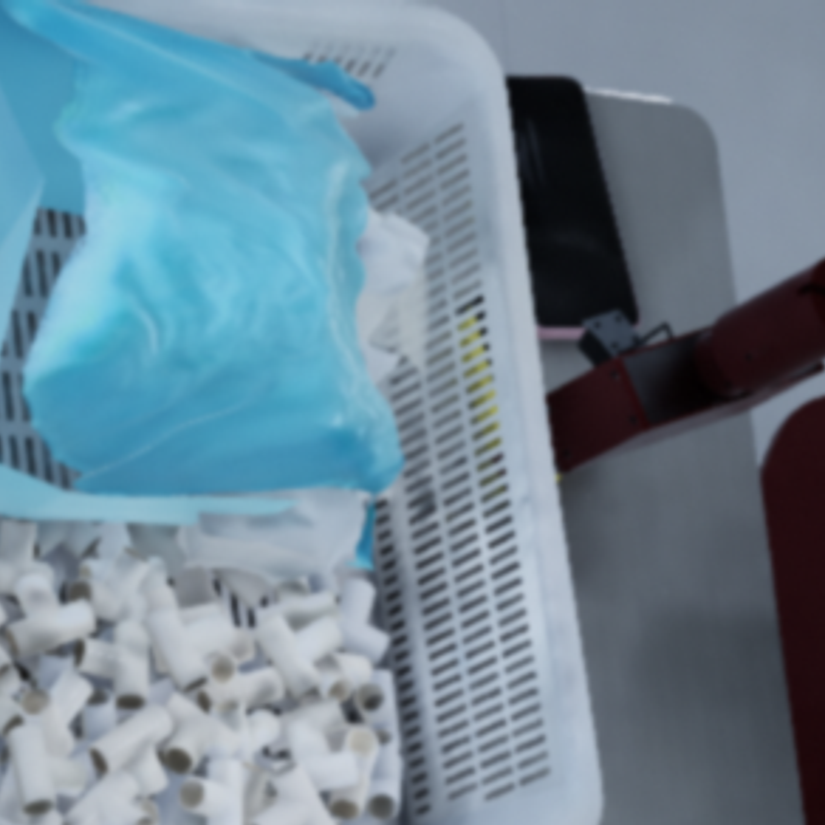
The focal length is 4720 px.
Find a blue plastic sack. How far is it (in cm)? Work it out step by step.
Pixel: (235, 213)
Endpoints: (134, 17), (174, 525)
Apparent size = √((174 - 134)² + (525 - 17)²) = 510 px
Actual size ≈ 26.3 cm
Depth = focal length · actual size / apparent size = 4720 · 26.3 / 510 = 243.4 cm
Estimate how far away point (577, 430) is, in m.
2.515
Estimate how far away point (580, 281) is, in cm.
269.7
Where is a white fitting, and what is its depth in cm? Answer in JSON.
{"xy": [179, 639], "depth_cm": 244.9}
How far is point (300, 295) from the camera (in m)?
2.369
